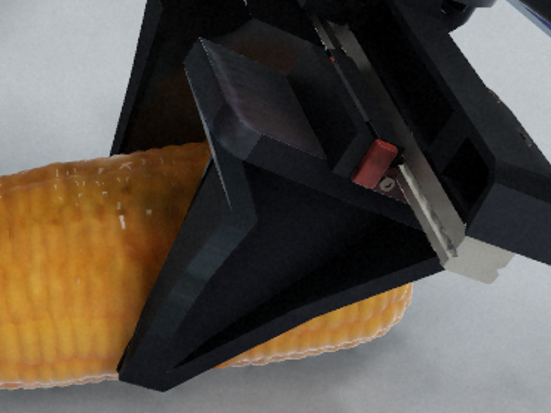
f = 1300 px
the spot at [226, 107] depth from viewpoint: 8 in.
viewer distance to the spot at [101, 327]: 10 in.
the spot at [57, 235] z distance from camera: 10 in.
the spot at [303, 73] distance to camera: 8 in.
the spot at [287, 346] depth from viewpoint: 10 in.
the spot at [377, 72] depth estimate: 8 in.
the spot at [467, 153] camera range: 7 in.
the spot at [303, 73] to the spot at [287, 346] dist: 3 in.
